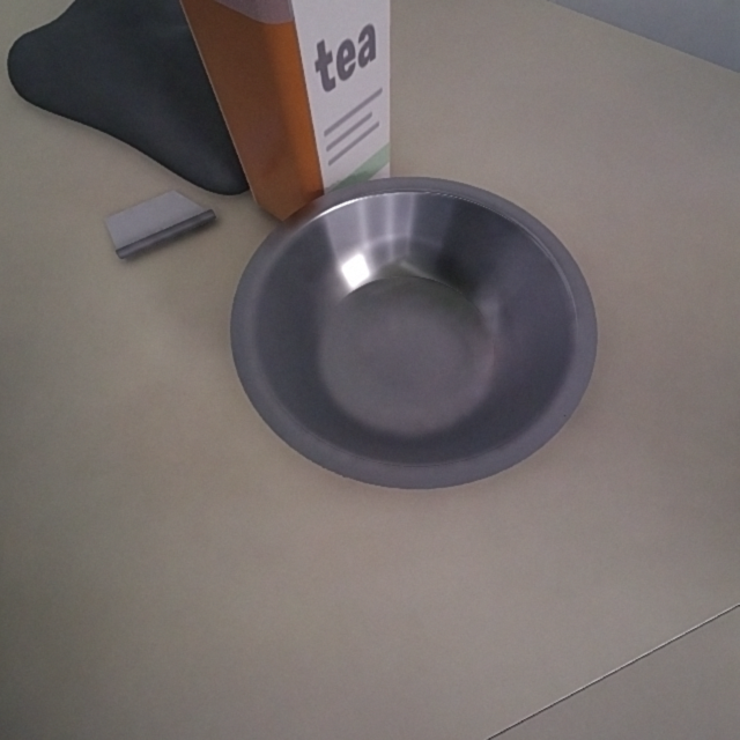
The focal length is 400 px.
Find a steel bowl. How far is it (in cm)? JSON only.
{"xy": [384, 291], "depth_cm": 25.2}
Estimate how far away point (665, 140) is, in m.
0.305
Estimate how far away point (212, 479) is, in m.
0.211
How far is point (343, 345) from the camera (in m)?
0.239
